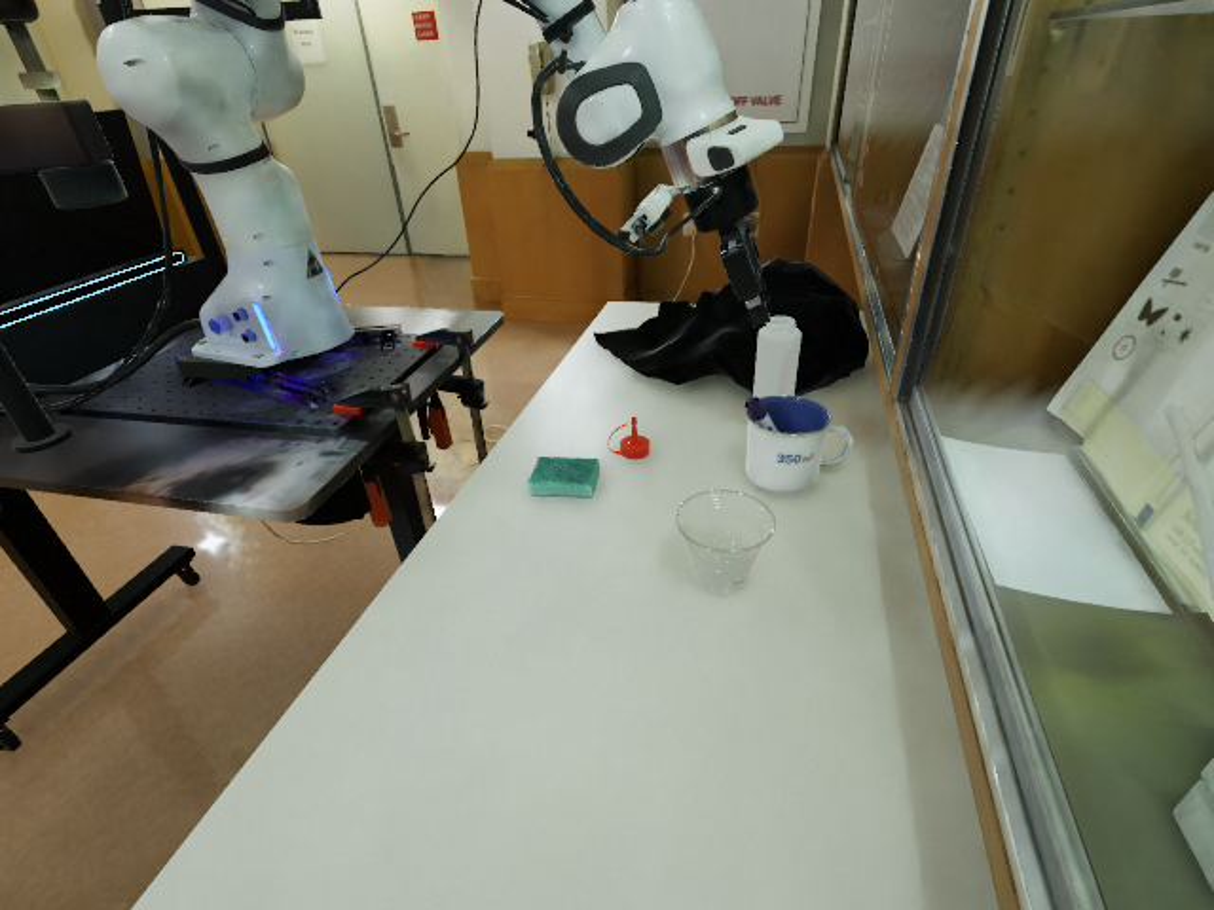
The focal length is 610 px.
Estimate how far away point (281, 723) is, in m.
0.51
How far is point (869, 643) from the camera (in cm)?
55.0
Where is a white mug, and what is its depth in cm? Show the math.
Location: (776, 465)
Edges: (747, 443), (851, 443)
Span in pixels = 851 - 747 = 104 px
Real span ≈ 13.3 cm
Depth = focal length × real span / span in pixels = 610 × 13.3 / 104 = 78.0 cm
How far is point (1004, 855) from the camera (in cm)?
30.7
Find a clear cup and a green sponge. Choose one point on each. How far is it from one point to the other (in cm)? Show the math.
Clear cup: pixel (727, 545), depth ≈ 64.8 cm
Green sponge: pixel (551, 484), depth ≈ 75.2 cm
Difference in the image plane ≈ 20.4 cm
Depth difference = 75.2 - 64.8 = 10.4 cm
Straight-line distance = √(difference in the image plane² + depth difference²) = √(20.4² + 10.4²) = 22.9 cm
